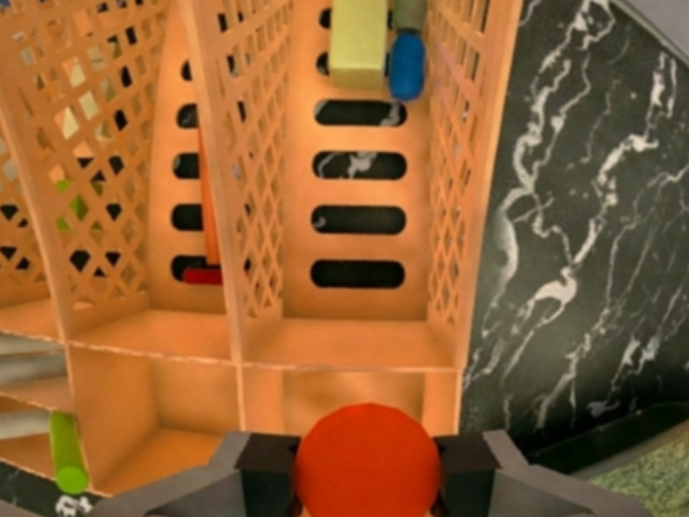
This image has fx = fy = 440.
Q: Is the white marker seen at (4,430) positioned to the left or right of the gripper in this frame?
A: left
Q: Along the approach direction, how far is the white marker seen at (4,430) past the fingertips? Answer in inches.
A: 2.5
